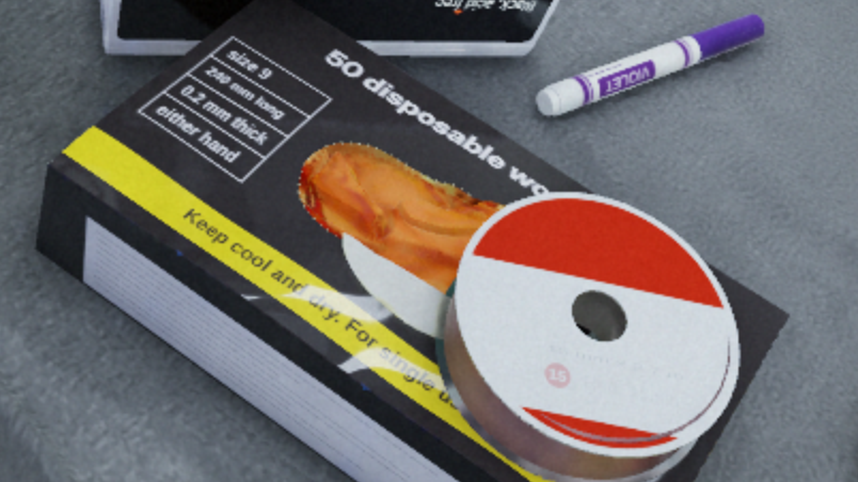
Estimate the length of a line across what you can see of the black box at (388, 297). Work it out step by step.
Physical size ≈ 13.9 cm
Edge pixels: (298, 440), (496, 130)
Size in the image = √((496 − 298)² + (440 − 130)²) = 368 px
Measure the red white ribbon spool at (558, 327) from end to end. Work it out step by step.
Physical size ≈ 9.6 cm
Edge pixels: (456, 277), (723, 410)
Size in the image = √((723 − 456)² + (410 − 277)²) = 298 px
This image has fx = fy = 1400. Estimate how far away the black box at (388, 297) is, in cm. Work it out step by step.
Distance = focal length × physical size / size in the image = 1400 × 13.9 / 368 = 52.9 cm
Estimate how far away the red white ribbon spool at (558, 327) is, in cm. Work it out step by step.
Distance = focal length × physical size / size in the image = 1400 × 9.6 / 298 = 45.1 cm
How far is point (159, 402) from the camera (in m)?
0.50
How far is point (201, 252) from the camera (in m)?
0.48
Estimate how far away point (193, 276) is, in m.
0.48
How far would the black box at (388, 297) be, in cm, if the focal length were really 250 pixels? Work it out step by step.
Distance = focal length × physical size / size in the image = 250 × 13.9 / 368 = 9.4 cm
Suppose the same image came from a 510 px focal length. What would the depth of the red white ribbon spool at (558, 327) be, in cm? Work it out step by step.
Distance = focal length × physical size / size in the image = 510 × 9.6 / 298 = 16.4 cm
